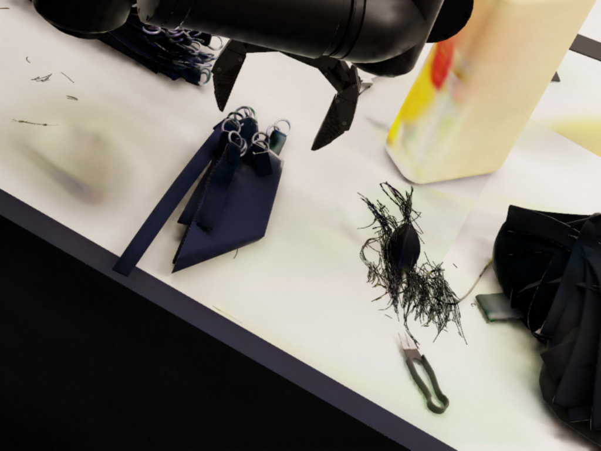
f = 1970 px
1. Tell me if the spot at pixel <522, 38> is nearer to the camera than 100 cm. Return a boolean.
False
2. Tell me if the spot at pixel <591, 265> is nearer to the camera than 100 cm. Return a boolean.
False
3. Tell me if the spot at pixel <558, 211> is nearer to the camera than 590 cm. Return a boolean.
True
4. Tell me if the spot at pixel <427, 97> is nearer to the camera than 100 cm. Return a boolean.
False
